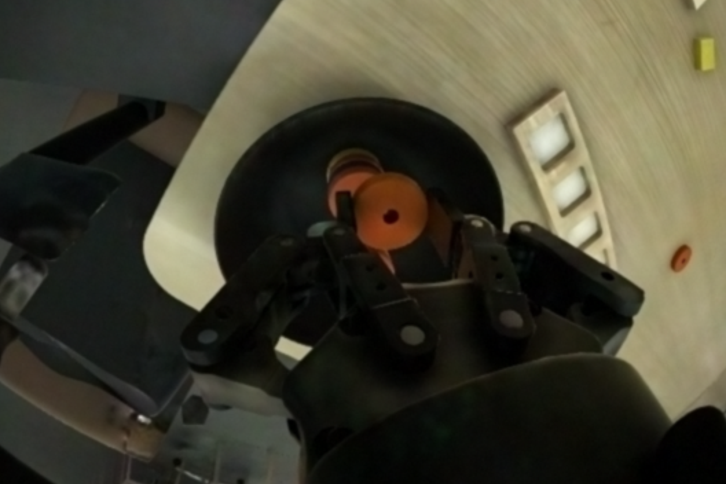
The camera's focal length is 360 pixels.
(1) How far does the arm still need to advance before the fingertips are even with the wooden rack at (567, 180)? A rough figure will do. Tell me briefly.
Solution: Approximately 7 cm.
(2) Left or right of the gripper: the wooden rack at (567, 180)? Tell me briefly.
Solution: Hmm, right.
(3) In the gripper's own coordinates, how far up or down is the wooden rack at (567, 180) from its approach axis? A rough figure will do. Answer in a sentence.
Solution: The gripper should go 1 cm down.
